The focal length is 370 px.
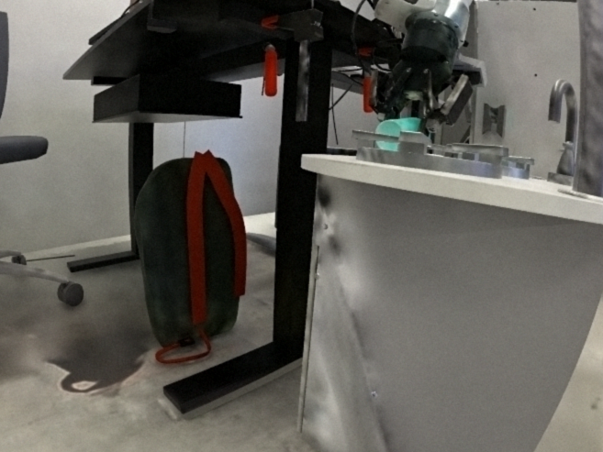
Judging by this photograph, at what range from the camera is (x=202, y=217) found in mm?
715

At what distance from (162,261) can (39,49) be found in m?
1.187

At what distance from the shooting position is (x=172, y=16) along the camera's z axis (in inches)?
21.53

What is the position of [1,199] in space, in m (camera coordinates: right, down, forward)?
(-1.198, -0.118, 1.112)

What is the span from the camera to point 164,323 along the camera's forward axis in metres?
0.720

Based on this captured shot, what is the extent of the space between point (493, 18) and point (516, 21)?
0.173 ft

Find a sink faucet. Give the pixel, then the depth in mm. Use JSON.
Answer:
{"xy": [568, 90], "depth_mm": 435}

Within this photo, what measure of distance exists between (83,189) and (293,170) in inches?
47.46

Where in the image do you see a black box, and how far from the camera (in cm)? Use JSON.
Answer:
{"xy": [170, 87], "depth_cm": 79.8}

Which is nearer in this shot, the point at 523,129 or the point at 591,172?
the point at 591,172

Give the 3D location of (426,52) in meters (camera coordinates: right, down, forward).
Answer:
(0.157, -0.220, 0.408)

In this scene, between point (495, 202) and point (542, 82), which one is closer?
point (495, 202)

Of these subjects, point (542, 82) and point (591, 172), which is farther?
point (542, 82)

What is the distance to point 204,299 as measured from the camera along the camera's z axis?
0.760m

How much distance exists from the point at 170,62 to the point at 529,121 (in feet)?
3.035

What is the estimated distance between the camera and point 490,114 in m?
0.667

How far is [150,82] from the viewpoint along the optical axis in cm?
75.9

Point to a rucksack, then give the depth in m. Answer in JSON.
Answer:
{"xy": [187, 248], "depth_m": 0.723}

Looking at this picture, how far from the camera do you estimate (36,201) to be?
48.67 inches

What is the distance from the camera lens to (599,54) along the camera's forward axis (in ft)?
0.540
